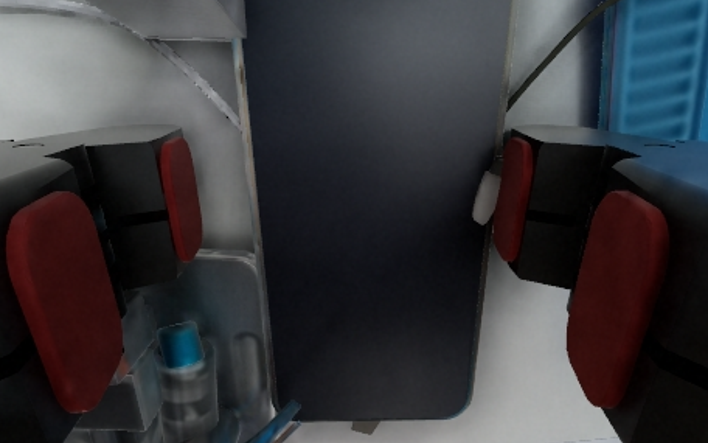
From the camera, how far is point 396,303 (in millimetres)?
173

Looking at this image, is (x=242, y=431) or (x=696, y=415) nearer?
(x=696, y=415)

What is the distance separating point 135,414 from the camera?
13.2 centimetres

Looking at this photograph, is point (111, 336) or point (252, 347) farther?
point (252, 347)

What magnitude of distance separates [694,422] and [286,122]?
0.440ft

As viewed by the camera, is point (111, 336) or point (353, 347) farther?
point (353, 347)

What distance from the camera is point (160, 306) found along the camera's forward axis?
7.03 inches

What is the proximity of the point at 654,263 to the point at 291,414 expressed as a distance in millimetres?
129

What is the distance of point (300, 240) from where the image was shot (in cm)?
16.7

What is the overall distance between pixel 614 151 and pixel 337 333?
0.360ft

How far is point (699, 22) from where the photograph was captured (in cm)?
15.1

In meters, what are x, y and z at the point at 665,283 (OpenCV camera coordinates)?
(0.043, 0.009, 0.064)

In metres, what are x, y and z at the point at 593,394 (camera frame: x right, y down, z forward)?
(0.041, 0.030, 0.075)

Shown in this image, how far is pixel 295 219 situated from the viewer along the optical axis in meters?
0.17

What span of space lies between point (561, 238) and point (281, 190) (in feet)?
0.29

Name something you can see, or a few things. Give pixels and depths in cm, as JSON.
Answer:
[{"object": "black phone", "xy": [354, 153], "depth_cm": 16.2}, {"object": "white cable", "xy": [48, 2], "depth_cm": 16.1}]

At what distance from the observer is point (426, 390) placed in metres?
0.18

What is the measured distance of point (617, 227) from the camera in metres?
0.08
